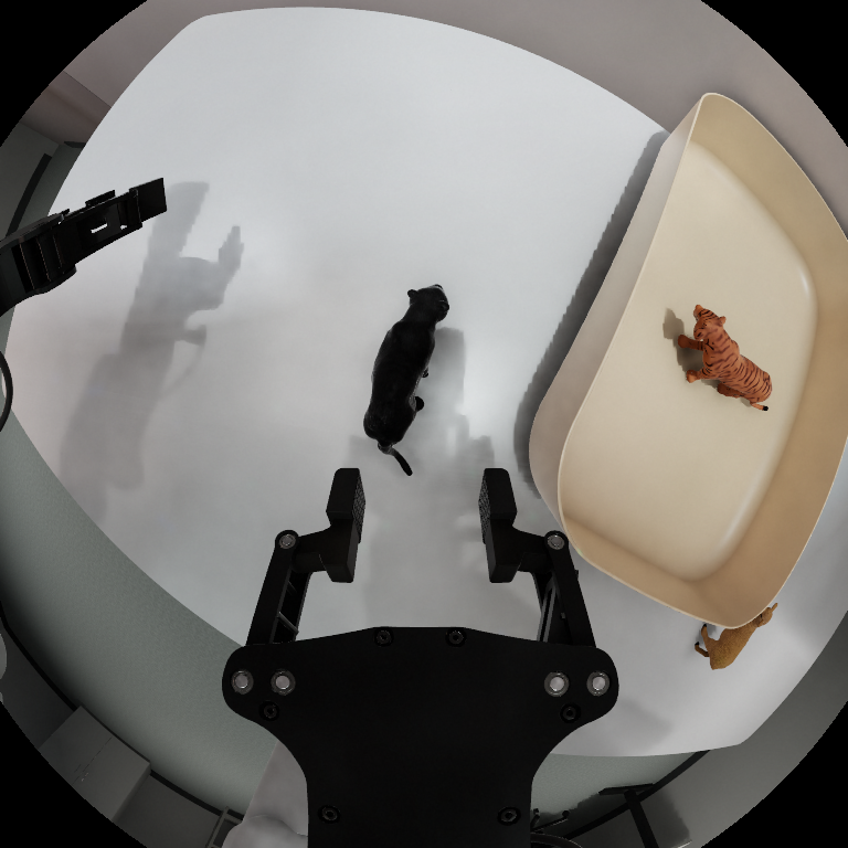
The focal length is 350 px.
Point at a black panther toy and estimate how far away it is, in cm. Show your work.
Position in the image: (412, 337)
Endpoints: (385, 453), (422, 288)
Apparent size = √((422 − 385)² + (453 − 288)²) = 169 px
Real size ≈ 8.6 cm
Depth = focal length × real size / apparent size = 350 × 8.6 / 169 = 17.8 cm
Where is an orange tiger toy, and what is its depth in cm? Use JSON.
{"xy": [745, 379], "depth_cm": 15.3}
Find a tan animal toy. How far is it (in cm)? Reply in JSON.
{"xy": [724, 658], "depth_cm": 18.4}
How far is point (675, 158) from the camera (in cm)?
12.3
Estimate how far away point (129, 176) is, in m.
0.194
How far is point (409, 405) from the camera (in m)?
0.168
